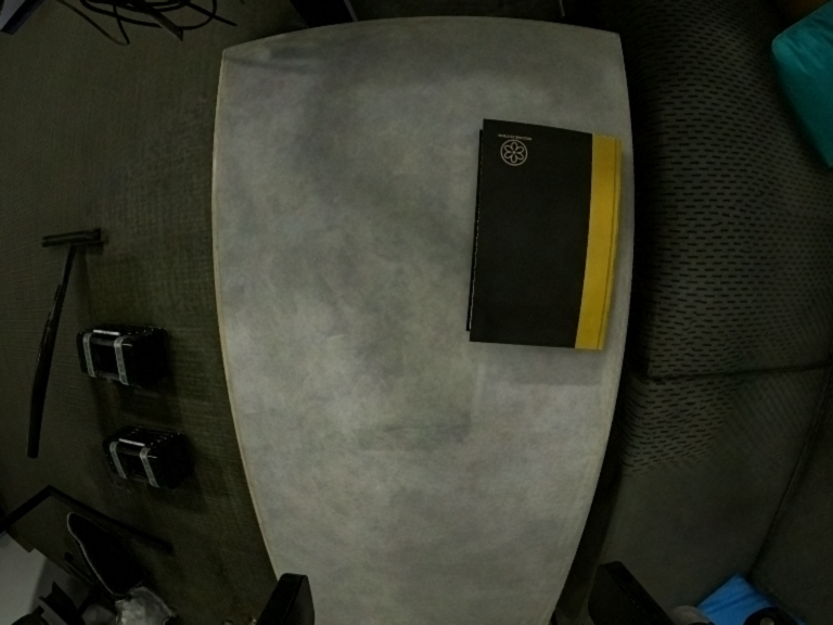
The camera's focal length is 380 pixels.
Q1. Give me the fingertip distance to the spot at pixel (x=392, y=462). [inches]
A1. 16.6 in

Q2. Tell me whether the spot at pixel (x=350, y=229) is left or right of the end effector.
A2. left

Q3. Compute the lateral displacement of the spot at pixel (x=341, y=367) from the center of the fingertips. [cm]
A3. 10.9 cm to the left

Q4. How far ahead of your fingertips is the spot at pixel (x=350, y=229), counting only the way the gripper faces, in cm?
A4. 33.8 cm

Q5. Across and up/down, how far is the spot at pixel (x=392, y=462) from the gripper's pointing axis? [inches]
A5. 1.8 in to the left; 4.7 in down

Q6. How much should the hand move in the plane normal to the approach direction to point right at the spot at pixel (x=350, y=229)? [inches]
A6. 3.6 in to the left; 7.4 in up

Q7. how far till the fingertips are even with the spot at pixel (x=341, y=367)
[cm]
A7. 37.6 cm

